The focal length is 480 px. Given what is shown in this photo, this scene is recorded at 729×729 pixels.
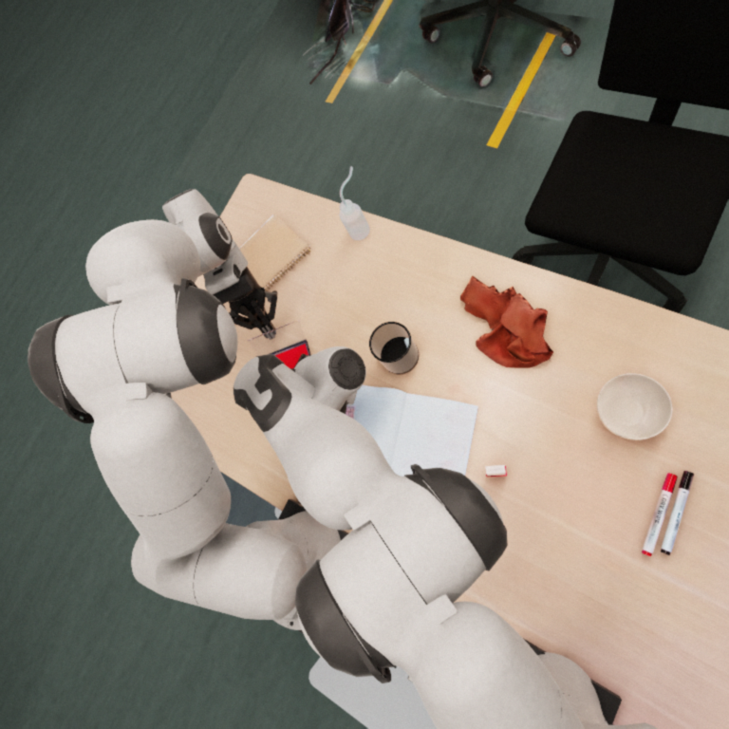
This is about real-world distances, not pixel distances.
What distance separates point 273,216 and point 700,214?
1075 mm

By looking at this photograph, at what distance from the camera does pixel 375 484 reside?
1.569 ft

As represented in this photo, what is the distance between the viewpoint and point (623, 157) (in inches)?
51.81

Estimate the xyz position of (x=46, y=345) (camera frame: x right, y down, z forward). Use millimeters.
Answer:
(-328, -20, 500)

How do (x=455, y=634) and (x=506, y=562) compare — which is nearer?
(x=455, y=634)

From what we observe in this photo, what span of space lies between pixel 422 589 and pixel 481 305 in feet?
2.301

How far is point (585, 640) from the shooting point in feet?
2.701

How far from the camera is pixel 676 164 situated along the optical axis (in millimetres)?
1270

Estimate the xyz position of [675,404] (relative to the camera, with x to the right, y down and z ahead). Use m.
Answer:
(0.566, 0.074, 0.884)

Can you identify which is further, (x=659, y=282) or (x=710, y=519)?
(x=659, y=282)

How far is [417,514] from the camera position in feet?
1.470

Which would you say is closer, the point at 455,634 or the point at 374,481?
the point at 455,634

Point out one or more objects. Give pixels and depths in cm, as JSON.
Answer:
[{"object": "translucent squeeze bottle", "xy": [361, 226], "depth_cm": 111.6}, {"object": "black chair", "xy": [607, 189], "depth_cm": 130.4}, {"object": "black whiteboard marker", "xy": [666, 542], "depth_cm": 81.7}, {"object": "white bowl", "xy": [643, 405], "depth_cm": 89.0}, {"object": "office chair", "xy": [480, 71], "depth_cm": 201.2}, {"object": "black pen holder", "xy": [386, 335], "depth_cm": 103.5}]

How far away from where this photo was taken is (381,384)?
1.050 meters

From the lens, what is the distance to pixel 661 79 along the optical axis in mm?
1202

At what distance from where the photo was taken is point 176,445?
0.500 metres

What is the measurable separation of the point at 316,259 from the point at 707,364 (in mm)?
842

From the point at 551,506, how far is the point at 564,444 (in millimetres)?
117
